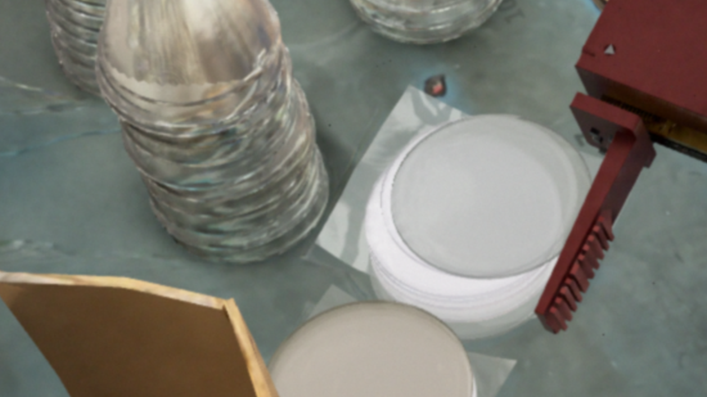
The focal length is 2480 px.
Q1. How far is it from the spot at pixel column 162, row 141 over to the silver reflector at column 179, row 30, in m?
A1. 0.060 meters.

Q2. How far is it from the brown box at column 111, row 362 over to the disc at column 504, row 307, in m?
A2. 0.199 meters.

Q3. How far is it from the spot at pixel column 144, row 127 over to the translucent plastic lid at column 465, row 213, in m?
A3. 0.144 meters.

